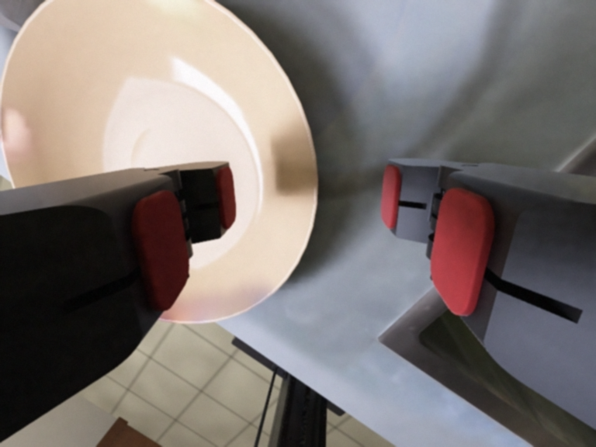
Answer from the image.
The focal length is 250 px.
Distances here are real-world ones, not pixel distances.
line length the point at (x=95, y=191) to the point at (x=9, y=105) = 8.4 inches
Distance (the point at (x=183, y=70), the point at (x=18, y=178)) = 6.3 inches
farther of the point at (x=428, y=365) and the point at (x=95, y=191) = the point at (x=428, y=365)
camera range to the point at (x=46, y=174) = 8.1 inches
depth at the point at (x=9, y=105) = 7.1 inches
